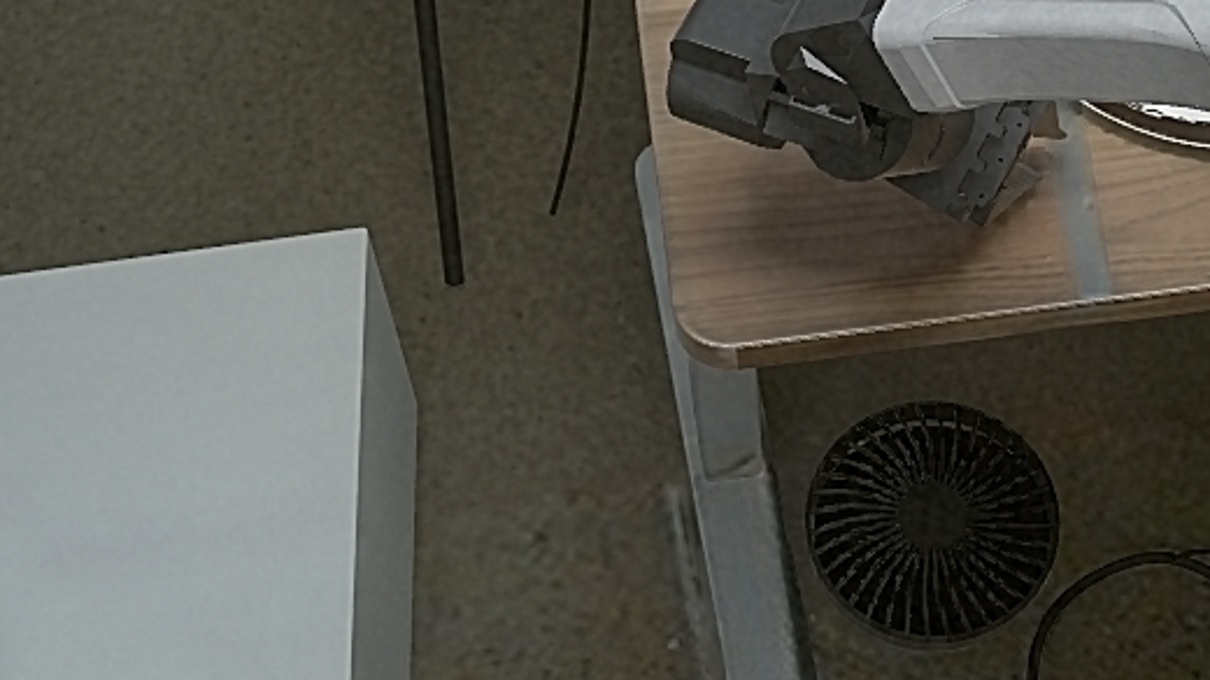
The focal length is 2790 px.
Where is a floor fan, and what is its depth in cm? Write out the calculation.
Location: (950, 546)
Edge pixels: (805, 526), (1061, 526)
Size in pixels = 1061 - 805 = 256 px
Real size ~ 20.8 cm
Depth = focal length * real size / size in pixels = 2790 * 20.8 / 256 = 226.7 cm
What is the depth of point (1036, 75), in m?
1.175
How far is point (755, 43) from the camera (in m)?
1.281
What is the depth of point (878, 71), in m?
1.207
